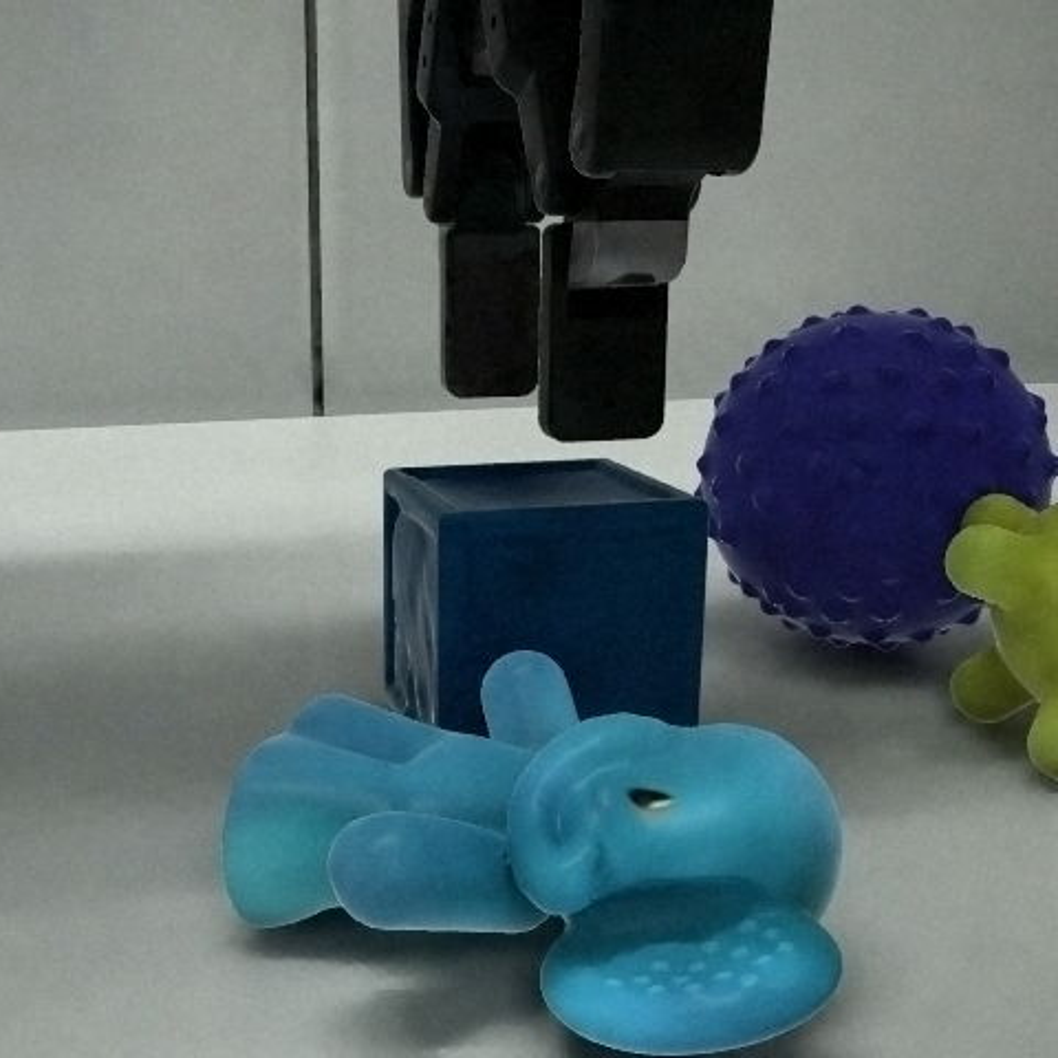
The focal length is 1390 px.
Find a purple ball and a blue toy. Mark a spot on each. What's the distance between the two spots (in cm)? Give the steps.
Purple ball: pixel (847, 505), depth ≈ 31.5 cm
Blue toy: pixel (657, 920), depth ≈ 18.5 cm
Difference in the image plane ≈ 9.2 cm
Depth difference = 31.5 - 18.5 = 13.0 cm
Straight-line distance = √(difference in the image plane² + depth difference²) = √(9.2² + 13.0²) = 15.9 cm
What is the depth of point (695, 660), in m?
0.274
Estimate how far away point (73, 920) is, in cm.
22.1
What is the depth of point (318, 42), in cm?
74.3
